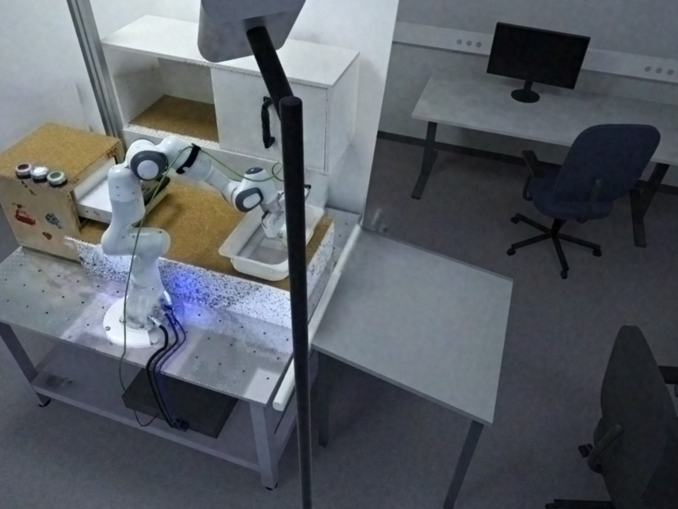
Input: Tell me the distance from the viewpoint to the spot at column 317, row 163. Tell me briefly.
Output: Close to 2.26m.
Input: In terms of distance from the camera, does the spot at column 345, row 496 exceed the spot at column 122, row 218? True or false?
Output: True
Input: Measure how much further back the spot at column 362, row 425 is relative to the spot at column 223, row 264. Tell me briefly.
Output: 0.60m, approximately.
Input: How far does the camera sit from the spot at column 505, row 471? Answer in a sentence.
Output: The camera is 2.63m from the spot at column 505, row 471.
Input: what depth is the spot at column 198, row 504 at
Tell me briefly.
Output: Somewhere near 2.48m.
